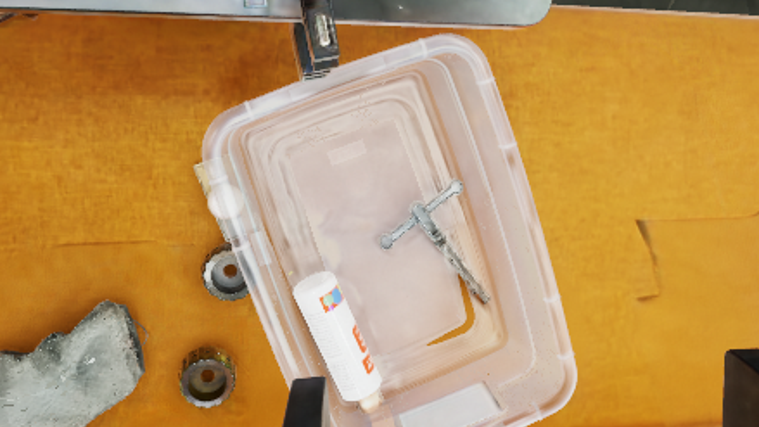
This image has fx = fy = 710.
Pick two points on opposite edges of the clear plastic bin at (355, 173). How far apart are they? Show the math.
Actual size ~ 28.1 cm
Opposite edges: (259, 314), (537, 212)
Size in the image = sqrt((537 - 259)**2 + (314 - 212)**2) = 296 px
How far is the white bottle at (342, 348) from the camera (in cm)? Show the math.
Actual size ~ 14.5 cm
Opposite edges: (310, 276), (365, 397)
Size in the image = sqrt((365 - 310)**2 + (397 - 276)**2) = 133 px
Depth = focal length * actual size / size in the image = 710 * 14.5 / 133 = 77.4 cm
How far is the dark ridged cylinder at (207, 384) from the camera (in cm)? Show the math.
Actual size ~ 6.4 cm
Opposite edges: (207, 347), (207, 407)
Size in the image = 407 - 347 = 60 px
Depth = focal length * actual size / size in the image = 710 * 6.4 / 60 = 75.7 cm
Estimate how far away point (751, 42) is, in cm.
90.6
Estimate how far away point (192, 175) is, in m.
0.740
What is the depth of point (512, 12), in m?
0.488
